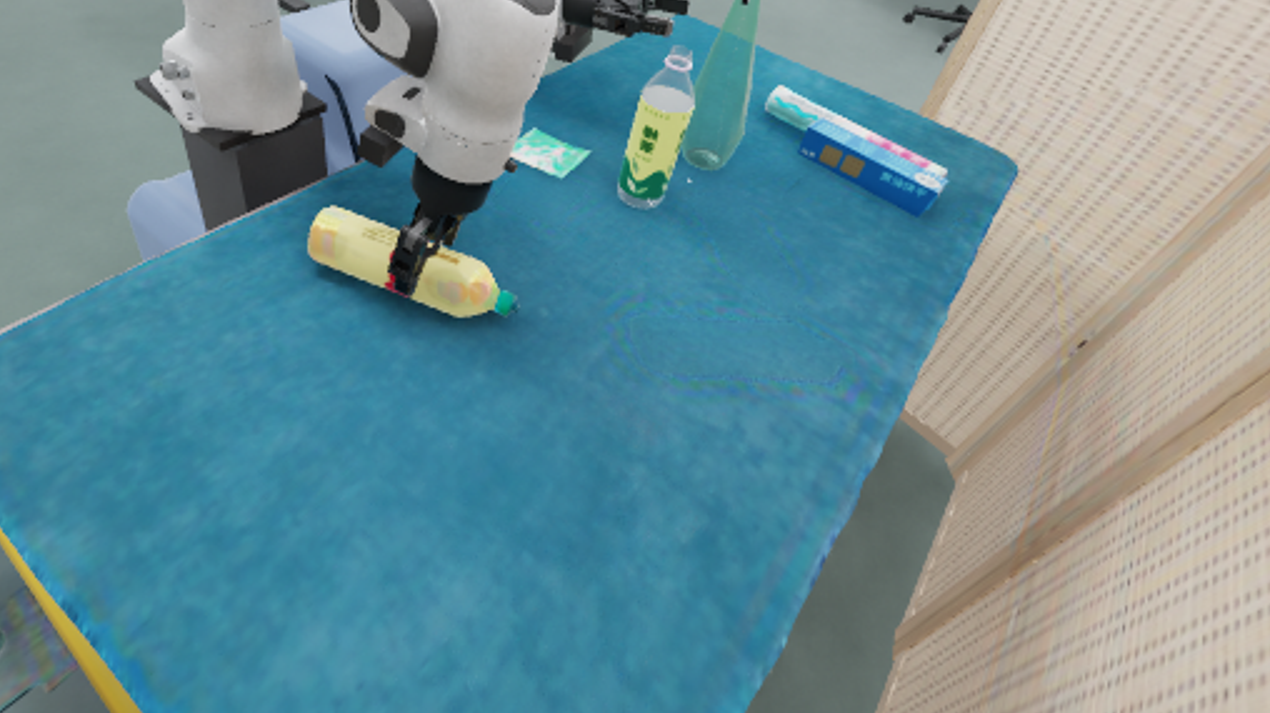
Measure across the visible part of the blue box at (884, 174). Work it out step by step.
Actual size: about 21.0 cm
Edges: (805, 135), (934, 200)
Size in the image = sqrt((934 - 805)^2 + (200 - 135)^2) = 144 px
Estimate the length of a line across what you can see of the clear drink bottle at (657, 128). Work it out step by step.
Actual size: about 21.1 cm
Edges: (632, 206), (685, 47)
Size in the image = sqrt((685 - 632)^2 + (206 - 47)^2) = 168 px
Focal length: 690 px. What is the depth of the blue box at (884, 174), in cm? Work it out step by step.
Distance from the camera = focal length * actual size / size in the image = 690 * 21.0 / 144 = 100.6 cm
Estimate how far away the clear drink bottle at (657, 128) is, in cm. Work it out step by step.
Distance from the camera = focal length * actual size / size in the image = 690 * 21.1 / 168 = 86.7 cm
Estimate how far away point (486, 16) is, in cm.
50.1
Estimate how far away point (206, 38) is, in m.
0.855
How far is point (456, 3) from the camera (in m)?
0.512
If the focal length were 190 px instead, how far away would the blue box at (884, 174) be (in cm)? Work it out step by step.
Distance from the camera = focal length * actual size / size in the image = 190 * 21.0 / 144 = 27.7 cm
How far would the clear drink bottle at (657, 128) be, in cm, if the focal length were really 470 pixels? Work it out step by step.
Distance from the camera = focal length * actual size / size in the image = 470 * 21.1 / 168 = 59.0 cm
